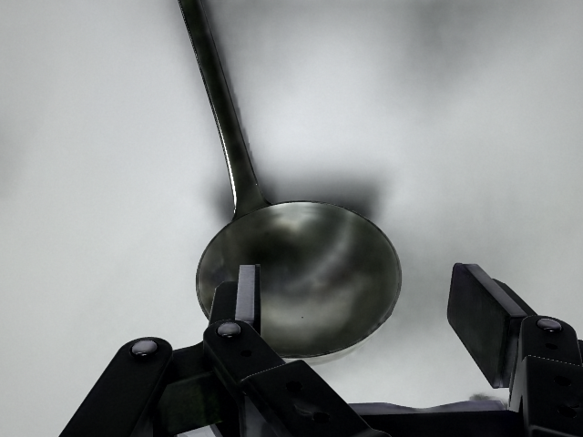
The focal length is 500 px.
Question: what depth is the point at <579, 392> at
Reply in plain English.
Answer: It's roughly 89 mm from the lens.

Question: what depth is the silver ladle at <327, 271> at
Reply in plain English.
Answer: It's roughly 256 mm from the lens.

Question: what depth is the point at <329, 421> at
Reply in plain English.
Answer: It's roughly 81 mm from the lens.

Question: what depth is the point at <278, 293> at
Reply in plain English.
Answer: It's roughly 253 mm from the lens.

